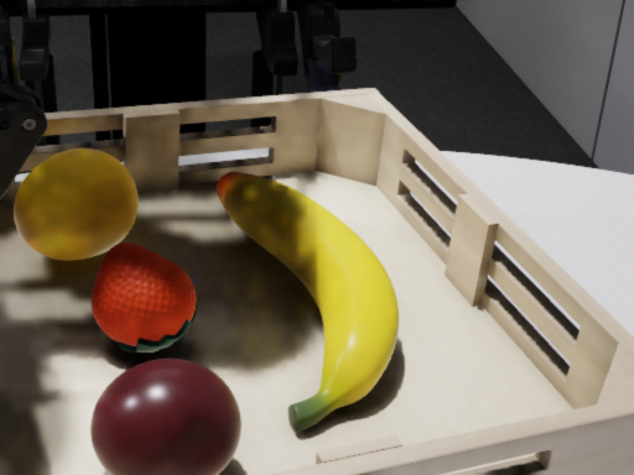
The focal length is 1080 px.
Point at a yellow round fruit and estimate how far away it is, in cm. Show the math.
Pixel: (61, 208)
Endpoints: (19, 233), (132, 177)
Apparent size = √((132 - 19)² + (233 - 177)²) = 126 px
Actual size ≈ 6.0 cm
Depth = focal length · actual size / apparent size = 1080 · 6.0 / 126 = 51.4 cm
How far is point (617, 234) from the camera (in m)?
0.617
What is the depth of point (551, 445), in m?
0.391
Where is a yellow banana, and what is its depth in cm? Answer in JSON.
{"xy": [369, 337], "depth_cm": 45.8}
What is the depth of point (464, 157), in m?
0.689
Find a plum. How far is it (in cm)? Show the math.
Pixel: (202, 438)
Endpoints: (93, 416), (239, 416)
Apparent size = 239 - 93 = 146 px
Actual size ≈ 5.3 cm
Depth = focal length · actual size / apparent size = 1080 · 5.3 / 146 = 39.2 cm
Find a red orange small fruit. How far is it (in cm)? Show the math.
Pixel: (139, 277)
Endpoints: (95, 279), (189, 326)
Apparent size = √((189 - 95)² + (326 - 279)²) = 105 px
Actual size ≈ 4.6 cm
Depth = focal length · actual size / apparent size = 1080 · 4.6 / 105 = 47.3 cm
